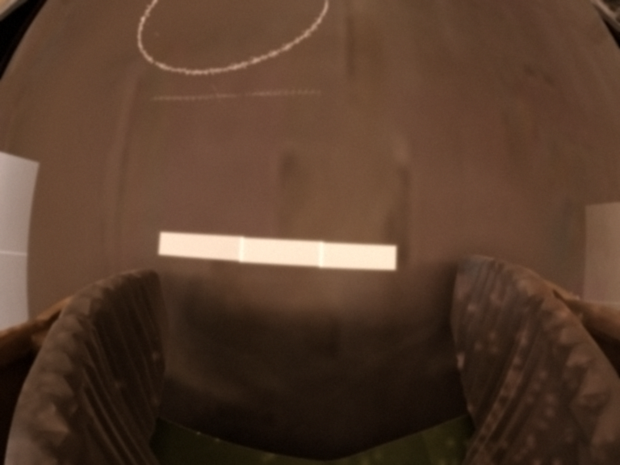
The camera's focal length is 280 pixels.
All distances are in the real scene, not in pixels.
[INFO] d(point (391, 202), point (179, 147)): 3 inches
[INFO] 3D dist point (457, 53) to point (173, 295): 7 inches
[INFO] point (391, 202) distance from viewpoint: 4 inches
[INFO] camera depth of point (556, 122): 4 inches
[INFO] depth of point (457, 53): 4 inches
[INFO] point (173, 295) depth (from camera): 4 inches
[INFO] point (115, 14) distance from lens: 5 inches
[INFO] point (179, 147) distance from lens: 4 inches
